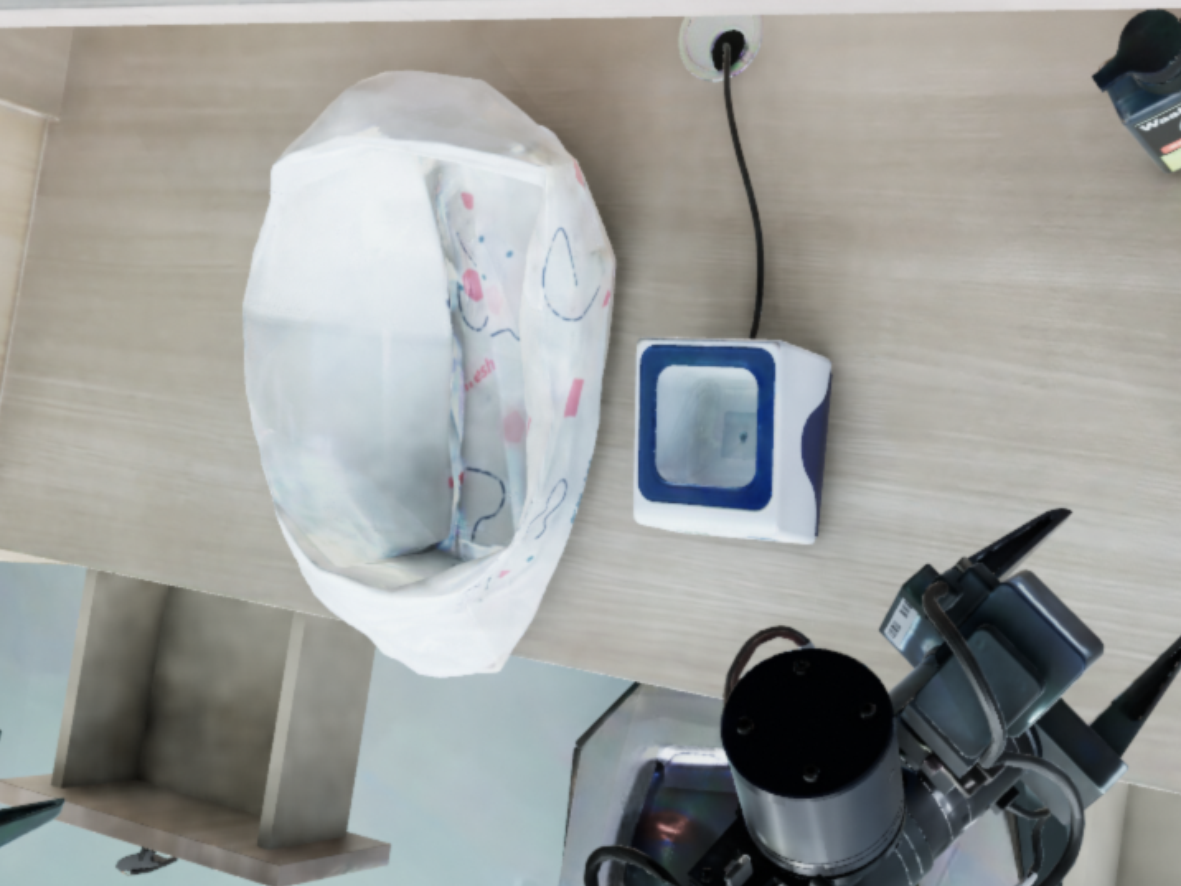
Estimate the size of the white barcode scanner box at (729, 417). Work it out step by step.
Physical size ≈ 11.1 cm
Edges: (719, 536), (736, 338)
Apparent size = √((736 − 719)² + (536 − 338)²) = 199 px
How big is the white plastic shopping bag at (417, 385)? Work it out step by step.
Physical size ≈ 35.6 cm
Edges: (384, 655), (456, 76)
Apparent size = √((456 − 384)² + (655 − 76)²) = 583 px
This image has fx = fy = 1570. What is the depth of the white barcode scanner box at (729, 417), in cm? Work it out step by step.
Depth = focal length × physical size / apparent size = 1570 × 11.1 / 199 = 87.6 cm
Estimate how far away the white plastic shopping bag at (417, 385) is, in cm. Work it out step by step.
Depth = focal length × physical size / apparent size = 1570 × 35.6 / 583 = 95.9 cm
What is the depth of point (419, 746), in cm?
192.0
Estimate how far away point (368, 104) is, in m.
0.929
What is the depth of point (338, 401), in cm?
100.9
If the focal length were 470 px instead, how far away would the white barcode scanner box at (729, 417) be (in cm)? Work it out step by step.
Depth = focal length × physical size / apparent size = 470 × 11.1 / 199 = 26.2 cm
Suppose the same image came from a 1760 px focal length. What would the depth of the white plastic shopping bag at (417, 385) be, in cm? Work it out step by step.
Depth = focal length × physical size / apparent size = 1760 × 35.6 / 583 = 107.5 cm
